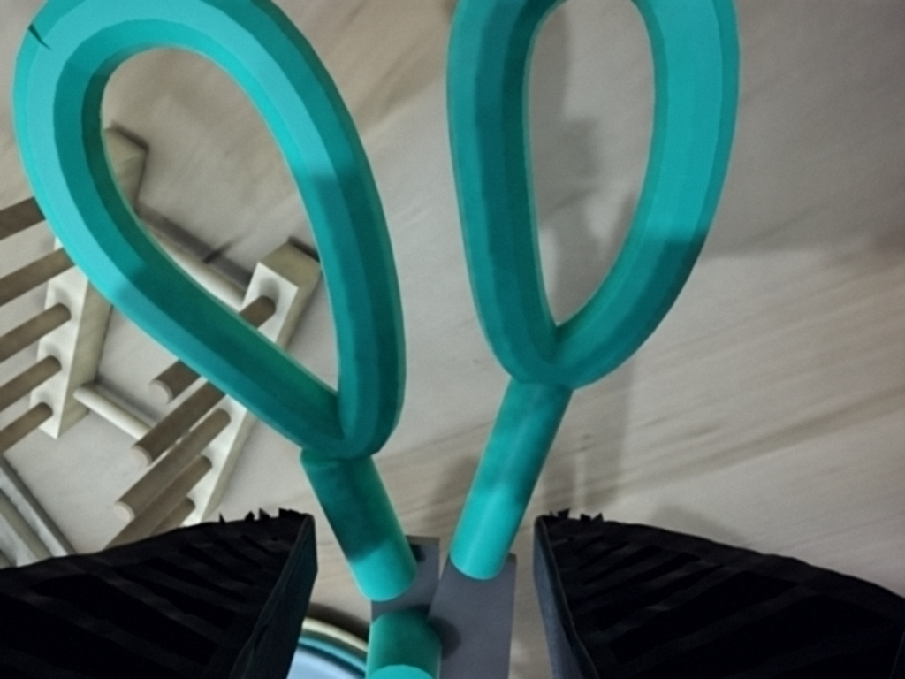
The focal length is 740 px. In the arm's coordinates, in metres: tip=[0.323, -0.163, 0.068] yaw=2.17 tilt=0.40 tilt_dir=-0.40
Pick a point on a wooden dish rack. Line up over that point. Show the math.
Wooden dish rack: at (65, 345)
Where the gripper would land: (561, 255)
Error right in the picture ≈ -0.172 m
Error up in the picture ≈ -0.053 m
Picture right, in the arm's axes = (cos(yaw), sin(yaw)) = (cos(2.17), sin(2.17)) = (-0.564, 0.826)
Picture up, in the arm's axes = (-sin(yaw), cos(yaw)) = (-0.826, -0.564)
Move = error right · picture right + error up · picture up = -0.172 · (-0.564, 0.826) + (-0.053) · (-0.826, -0.564) = (0.141, -0.112) m
New position = tip + move = (0.323, -0.163) + (0.141, -0.112) = (0.464, -0.275) m
Length of the move = √(0.141² + (-0.112)²) = 0.180 m
Lined up before the move (within 0.02 m)? 0.180 ≥ 0.02, so no
